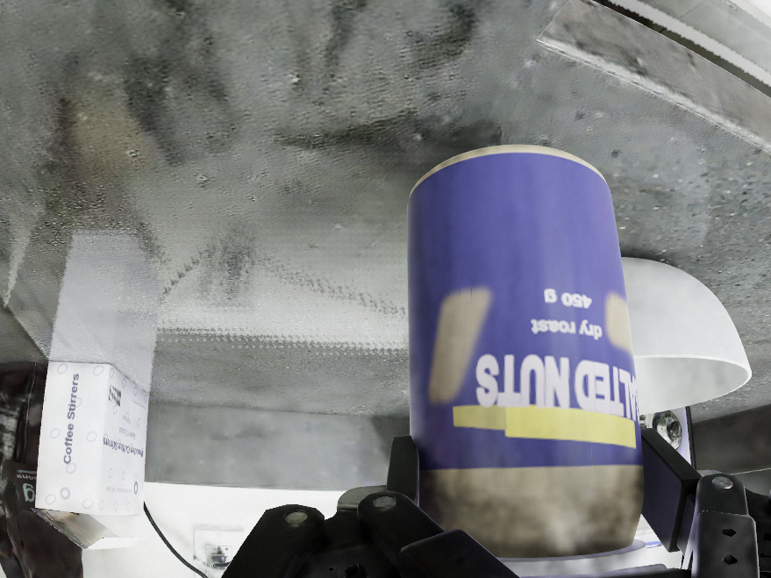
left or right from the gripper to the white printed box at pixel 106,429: left
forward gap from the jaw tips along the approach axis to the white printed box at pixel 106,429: 0.28 m
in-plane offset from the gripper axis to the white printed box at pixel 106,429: left: 0.32 m, down: 0.11 m
